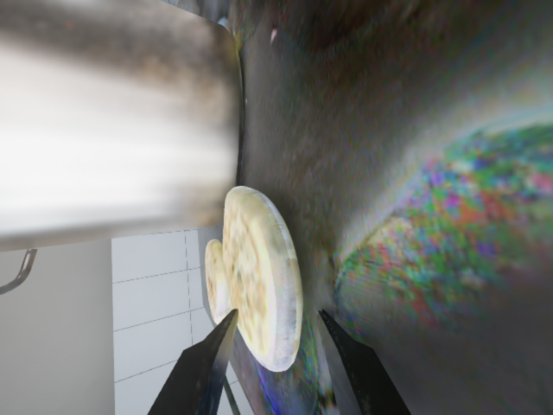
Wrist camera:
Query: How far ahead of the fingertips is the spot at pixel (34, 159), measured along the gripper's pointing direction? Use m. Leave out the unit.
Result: 0.04
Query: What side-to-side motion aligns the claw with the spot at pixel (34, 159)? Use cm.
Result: 17 left
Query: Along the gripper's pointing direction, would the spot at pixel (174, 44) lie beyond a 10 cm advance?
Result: No
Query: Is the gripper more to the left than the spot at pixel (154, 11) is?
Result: No
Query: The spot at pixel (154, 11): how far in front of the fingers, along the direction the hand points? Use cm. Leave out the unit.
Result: 9
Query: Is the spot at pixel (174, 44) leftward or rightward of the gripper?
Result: left
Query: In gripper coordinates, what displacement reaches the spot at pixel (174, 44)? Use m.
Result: 0.09 left / 0.19 up / 0.08 forward
